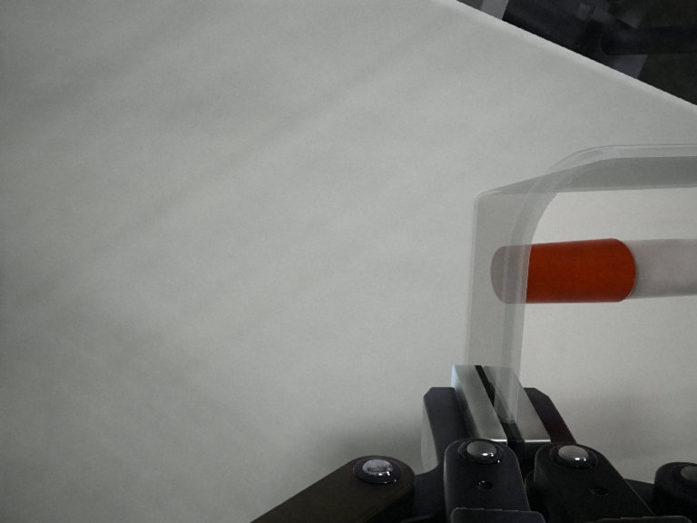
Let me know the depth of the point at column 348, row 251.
Approx. 262 millimeters.
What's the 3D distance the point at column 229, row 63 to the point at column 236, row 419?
Approx. 126 millimeters.
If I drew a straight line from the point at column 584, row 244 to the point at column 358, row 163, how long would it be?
Approx. 104 millimeters.
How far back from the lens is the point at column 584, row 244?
Approx. 171 millimeters.
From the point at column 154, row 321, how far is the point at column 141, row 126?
Approx. 66 millimeters.
